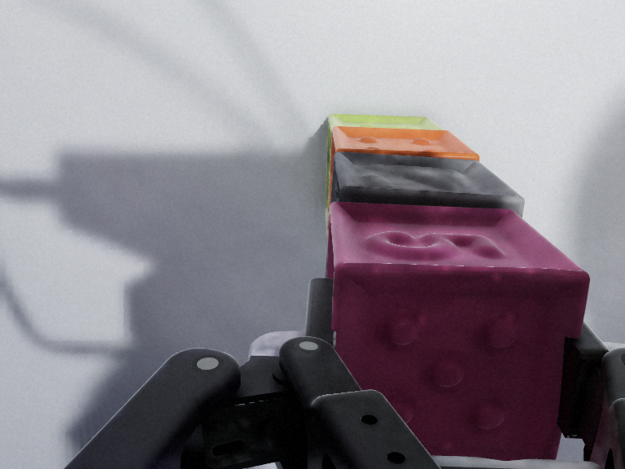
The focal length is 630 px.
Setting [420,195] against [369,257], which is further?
[420,195]

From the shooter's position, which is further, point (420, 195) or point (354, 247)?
point (420, 195)

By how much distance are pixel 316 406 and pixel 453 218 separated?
0.093 meters

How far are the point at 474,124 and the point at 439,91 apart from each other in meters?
0.026

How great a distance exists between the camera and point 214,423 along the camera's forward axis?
0.375 feet

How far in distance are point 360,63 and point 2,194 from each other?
209mm

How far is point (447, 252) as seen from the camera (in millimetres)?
151

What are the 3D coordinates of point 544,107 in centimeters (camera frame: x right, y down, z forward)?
(12.2, -6.7, 33.2)

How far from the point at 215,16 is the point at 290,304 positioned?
0.164m

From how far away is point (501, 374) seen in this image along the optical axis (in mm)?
144

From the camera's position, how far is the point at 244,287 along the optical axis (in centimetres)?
36.6

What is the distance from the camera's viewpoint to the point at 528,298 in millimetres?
137

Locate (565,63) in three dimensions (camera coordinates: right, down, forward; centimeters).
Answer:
(13.1, -8.8, 32.5)

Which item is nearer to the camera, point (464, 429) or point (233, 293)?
point (464, 429)

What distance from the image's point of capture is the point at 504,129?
0.336m

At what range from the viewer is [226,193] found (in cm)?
34.8

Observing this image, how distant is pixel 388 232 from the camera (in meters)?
0.162
